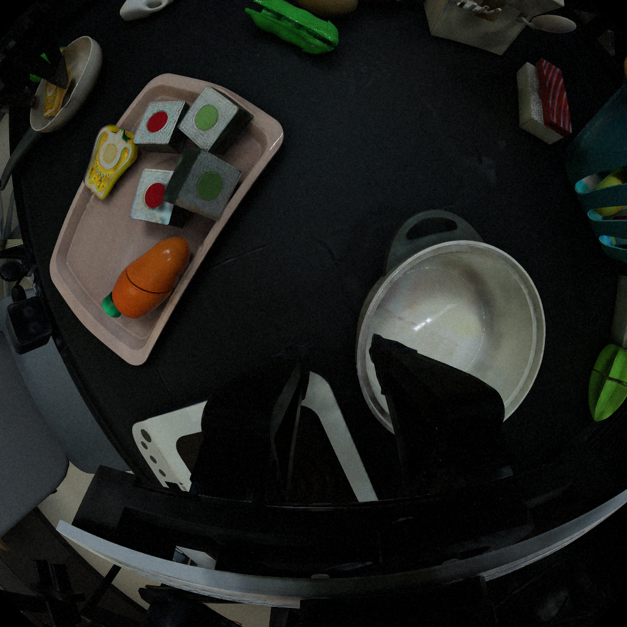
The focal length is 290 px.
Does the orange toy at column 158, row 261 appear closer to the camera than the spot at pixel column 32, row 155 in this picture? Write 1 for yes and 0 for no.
1
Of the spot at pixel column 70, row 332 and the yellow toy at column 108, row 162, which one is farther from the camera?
spot at pixel column 70, row 332
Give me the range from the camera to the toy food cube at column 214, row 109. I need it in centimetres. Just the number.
14.8
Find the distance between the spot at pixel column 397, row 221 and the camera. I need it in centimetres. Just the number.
18.5
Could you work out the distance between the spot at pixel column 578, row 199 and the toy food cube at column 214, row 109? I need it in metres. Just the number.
0.301
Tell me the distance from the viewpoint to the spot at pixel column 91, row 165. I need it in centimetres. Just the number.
17.0
